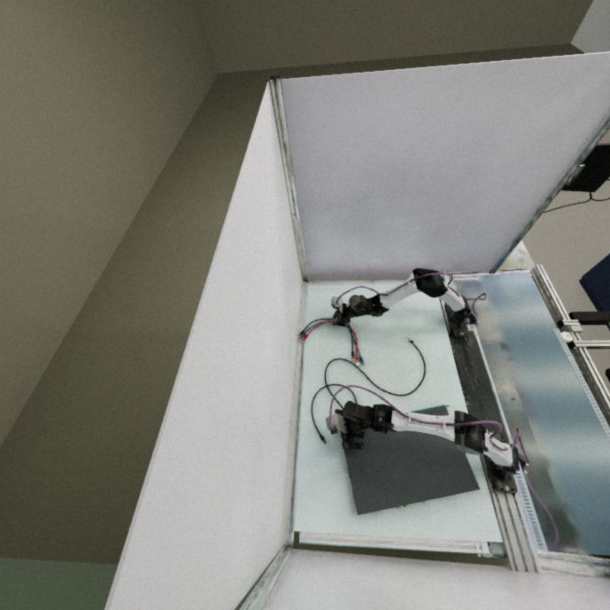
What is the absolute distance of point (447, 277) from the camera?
4.818 feet

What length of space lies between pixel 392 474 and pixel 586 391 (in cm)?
91.0

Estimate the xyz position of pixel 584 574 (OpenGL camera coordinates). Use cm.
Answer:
(89.9, -85.7, -81.5)

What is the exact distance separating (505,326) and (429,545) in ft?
3.242

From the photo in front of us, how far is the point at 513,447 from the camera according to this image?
0.870 m

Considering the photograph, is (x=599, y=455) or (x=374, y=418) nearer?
(x=374, y=418)

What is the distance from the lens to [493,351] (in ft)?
3.996

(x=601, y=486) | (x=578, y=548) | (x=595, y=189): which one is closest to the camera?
(x=578, y=548)

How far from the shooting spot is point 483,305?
135.4 centimetres

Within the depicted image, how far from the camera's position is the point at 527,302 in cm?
133.6

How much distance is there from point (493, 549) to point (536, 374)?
0.702 metres

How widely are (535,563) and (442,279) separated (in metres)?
0.988

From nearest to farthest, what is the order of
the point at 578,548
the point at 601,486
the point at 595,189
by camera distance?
the point at 578,548
the point at 601,486
the point at 595,189

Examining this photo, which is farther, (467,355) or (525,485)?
(467,355)

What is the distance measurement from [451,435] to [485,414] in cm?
49.4

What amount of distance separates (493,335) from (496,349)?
0.070m

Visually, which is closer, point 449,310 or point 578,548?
point 578,548

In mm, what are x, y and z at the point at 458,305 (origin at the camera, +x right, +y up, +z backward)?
(690, -5, -1160)

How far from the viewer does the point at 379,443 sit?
103.6 centimetres

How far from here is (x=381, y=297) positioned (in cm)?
117.1

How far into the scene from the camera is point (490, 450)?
0.786m

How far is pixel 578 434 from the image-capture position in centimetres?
100.8

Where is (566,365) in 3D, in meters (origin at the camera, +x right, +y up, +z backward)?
(1.179, -0.270, -1.151)
